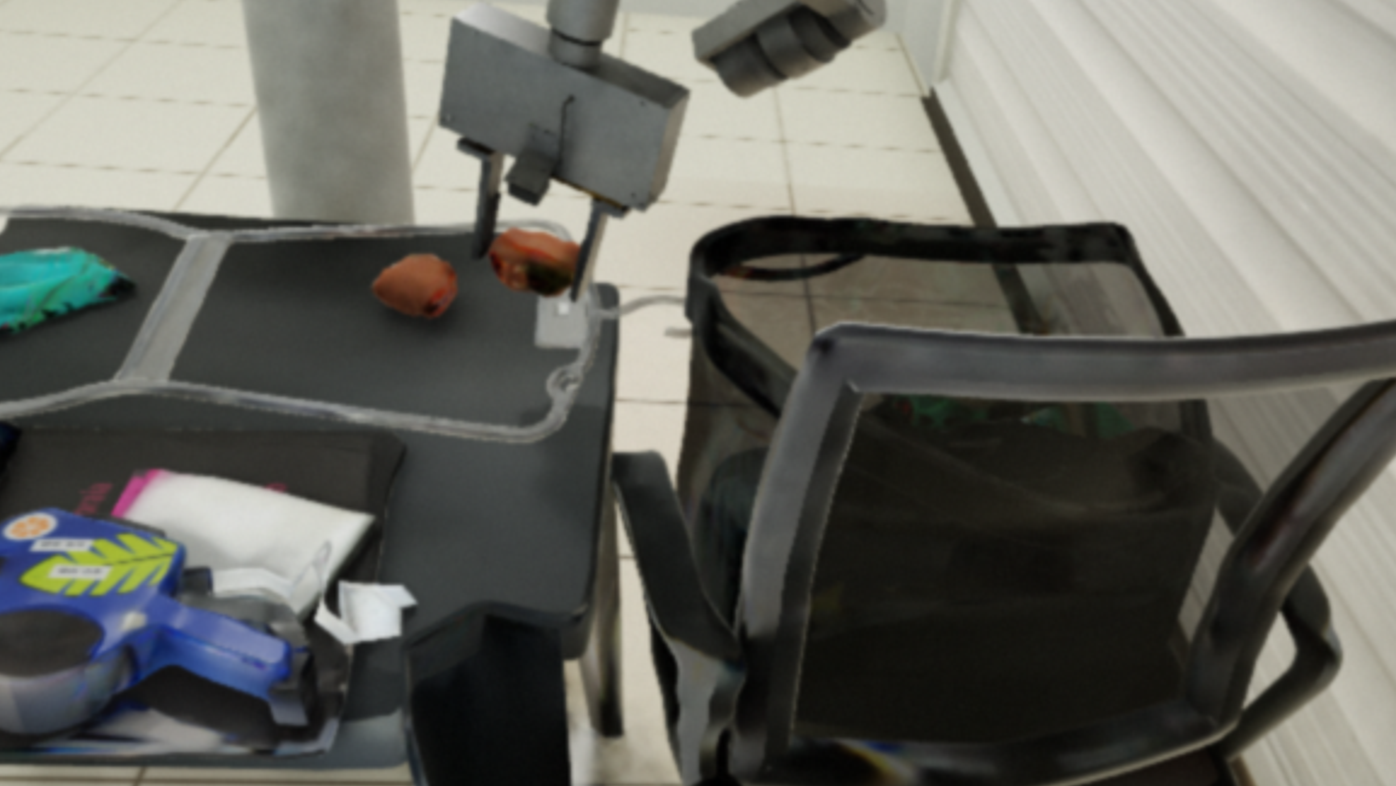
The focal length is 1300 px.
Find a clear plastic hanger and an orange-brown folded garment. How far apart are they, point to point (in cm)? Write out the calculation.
Clear plastic hanger: pixel (151, 366), depth: about 103.0 cm
Orange-brown folded garment: pixel (511, 250), depth: about 100.4 cm
Difference across the image: about 30.4 cm
Depth difference = 103.0 - 100.4 = 2.6 cm
Distance = sqrt(difference across the image^2 + depth difference^2) = sqrt(30.4^2 + 2.6^2) = 30.5 cm
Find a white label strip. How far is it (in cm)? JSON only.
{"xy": [371, 613], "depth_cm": 78.3}
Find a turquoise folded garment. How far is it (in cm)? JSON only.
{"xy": [73, 279], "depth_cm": 109.9}
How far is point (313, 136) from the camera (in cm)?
139.0
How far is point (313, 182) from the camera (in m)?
1.419
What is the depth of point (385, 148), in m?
1.435
